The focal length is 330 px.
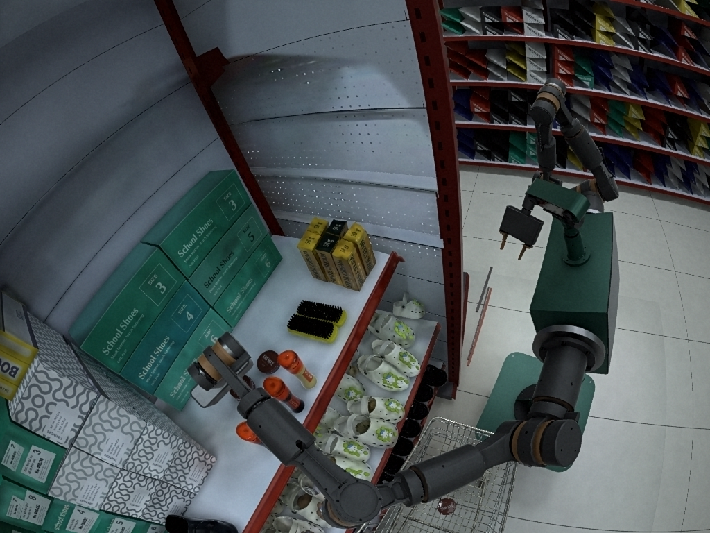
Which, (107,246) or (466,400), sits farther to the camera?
(466,400)

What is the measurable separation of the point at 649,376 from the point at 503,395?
1027mm

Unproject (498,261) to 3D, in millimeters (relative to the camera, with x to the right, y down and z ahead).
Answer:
(1018, -32, 2163)

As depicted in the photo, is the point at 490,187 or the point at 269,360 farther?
the point at 490,187

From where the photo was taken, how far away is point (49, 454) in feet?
0.98

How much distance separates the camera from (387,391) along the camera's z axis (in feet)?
3.41

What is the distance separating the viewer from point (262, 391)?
1.460 ft

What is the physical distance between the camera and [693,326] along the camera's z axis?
131.3 cm

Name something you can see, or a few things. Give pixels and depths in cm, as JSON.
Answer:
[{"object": "green shoe box", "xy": [188, 217], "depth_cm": 73.2}, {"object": "grey patterned shoe box", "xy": [46, 391], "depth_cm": 31.2}, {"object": "yellow carton", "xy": [341, 254], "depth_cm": 81.3}]

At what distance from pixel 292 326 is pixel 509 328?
1483 mm

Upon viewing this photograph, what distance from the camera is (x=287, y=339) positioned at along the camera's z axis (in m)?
0.86

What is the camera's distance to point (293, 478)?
34.47 inches

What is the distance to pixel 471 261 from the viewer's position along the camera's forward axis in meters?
2.23

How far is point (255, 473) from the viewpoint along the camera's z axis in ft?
2.02

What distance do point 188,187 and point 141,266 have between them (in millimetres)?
308

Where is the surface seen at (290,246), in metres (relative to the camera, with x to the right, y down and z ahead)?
(-0.223, -0.069, 1.123)

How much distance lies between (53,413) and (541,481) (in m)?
1.82

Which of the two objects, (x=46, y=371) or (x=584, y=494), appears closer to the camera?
(x=46, y=371)
